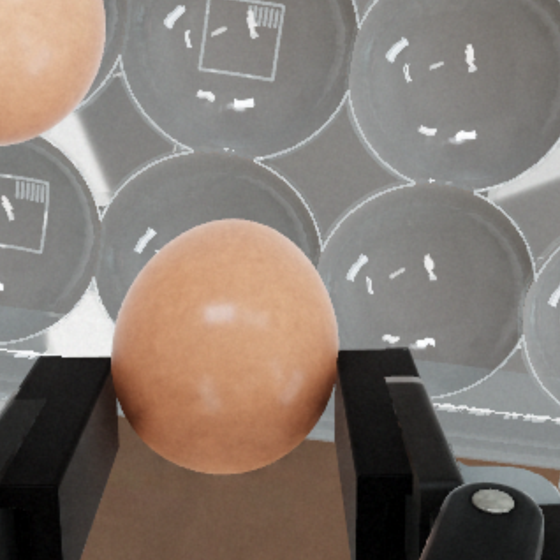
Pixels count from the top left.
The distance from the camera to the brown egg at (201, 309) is 0.15 m.
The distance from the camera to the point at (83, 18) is 0.16 m.
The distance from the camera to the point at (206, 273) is 0.15 m.
